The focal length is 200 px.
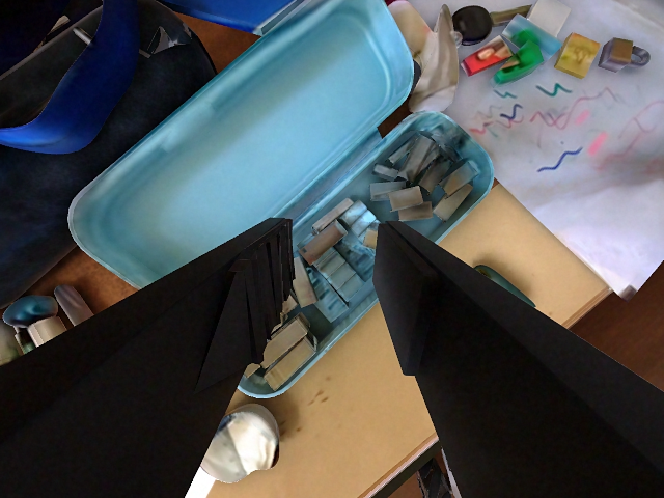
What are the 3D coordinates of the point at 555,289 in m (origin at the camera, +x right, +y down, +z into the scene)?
(0.164, 0.030, 0.145)

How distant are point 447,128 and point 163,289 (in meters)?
0.176

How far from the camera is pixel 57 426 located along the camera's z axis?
0.60 inches

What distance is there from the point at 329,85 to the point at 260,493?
0.917ft

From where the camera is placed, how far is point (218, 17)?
0.109 meters

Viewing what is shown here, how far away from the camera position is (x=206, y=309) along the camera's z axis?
0.107 feet

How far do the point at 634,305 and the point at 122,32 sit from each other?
1.659 m

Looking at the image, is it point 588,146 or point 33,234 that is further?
point 588,146

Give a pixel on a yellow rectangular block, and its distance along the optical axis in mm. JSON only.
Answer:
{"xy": [578, 52], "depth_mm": 151}

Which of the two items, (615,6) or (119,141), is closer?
(119,141)

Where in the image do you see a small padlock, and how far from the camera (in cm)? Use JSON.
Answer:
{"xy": [614, 57], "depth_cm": 14.8}

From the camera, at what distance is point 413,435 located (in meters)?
0.138

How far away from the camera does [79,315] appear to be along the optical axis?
0.445ft

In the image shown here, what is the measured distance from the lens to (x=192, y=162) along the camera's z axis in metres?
0.119

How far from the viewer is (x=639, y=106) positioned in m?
0.152

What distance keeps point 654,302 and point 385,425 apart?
1.564 metres

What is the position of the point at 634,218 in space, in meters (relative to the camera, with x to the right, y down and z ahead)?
(0.223, -0.023, 0.145)

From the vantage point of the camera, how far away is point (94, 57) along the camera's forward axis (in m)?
0.082

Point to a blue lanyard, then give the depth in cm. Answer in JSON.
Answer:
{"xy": [91, 73], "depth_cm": 8.4}

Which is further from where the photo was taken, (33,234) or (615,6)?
(615,6)

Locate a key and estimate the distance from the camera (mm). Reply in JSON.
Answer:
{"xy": [479, 27], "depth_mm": 151}
